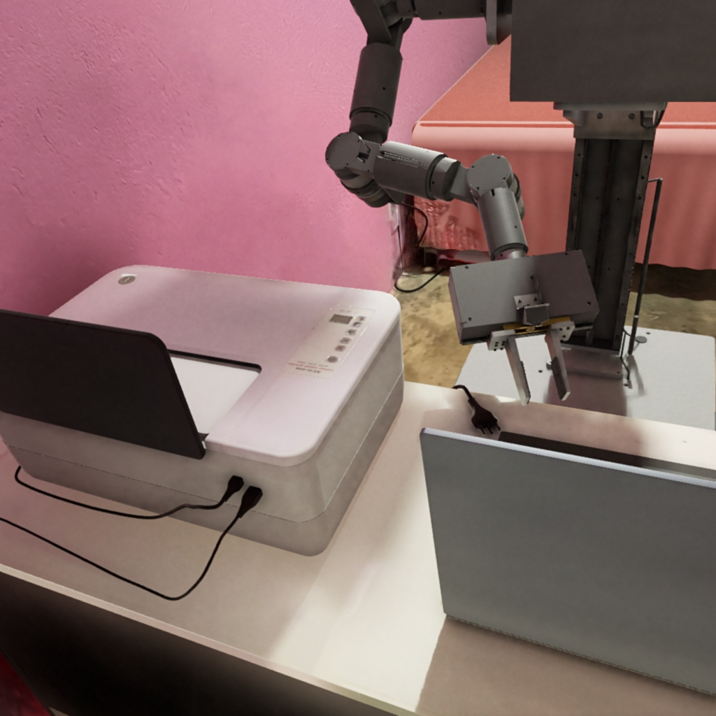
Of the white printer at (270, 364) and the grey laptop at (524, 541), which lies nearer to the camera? grey laptop
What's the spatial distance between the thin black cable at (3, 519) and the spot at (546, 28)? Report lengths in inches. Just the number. 37.6
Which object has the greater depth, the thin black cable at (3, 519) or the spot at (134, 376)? thin black cable at (3, 519)
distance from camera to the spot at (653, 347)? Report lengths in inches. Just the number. 60.0
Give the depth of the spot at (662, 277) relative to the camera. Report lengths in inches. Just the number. 93.8
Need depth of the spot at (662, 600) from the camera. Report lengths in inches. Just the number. 16.9
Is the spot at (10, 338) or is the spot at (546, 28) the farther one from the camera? spot at (546, 28)
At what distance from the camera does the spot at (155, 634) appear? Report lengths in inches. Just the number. 25.2
